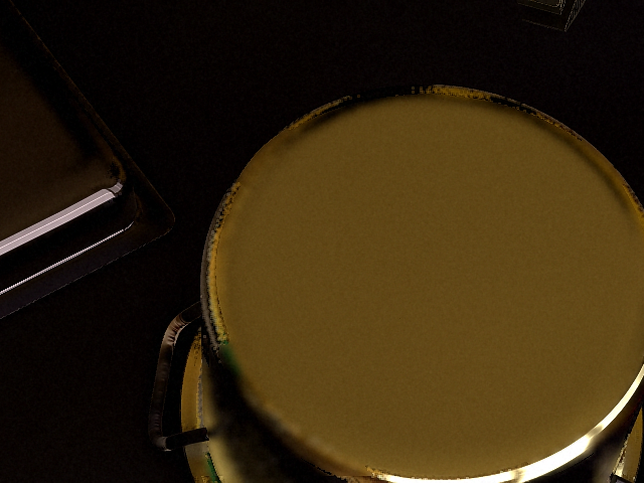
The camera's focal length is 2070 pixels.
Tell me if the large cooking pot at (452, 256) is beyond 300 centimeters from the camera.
No.
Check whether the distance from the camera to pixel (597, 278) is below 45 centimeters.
No.
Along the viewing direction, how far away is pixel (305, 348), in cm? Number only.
106.4
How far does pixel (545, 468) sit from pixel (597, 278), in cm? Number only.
11.1
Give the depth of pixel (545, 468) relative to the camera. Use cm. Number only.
104.4
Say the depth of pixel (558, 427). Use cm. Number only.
104.8
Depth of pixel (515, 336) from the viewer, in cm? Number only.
107.3
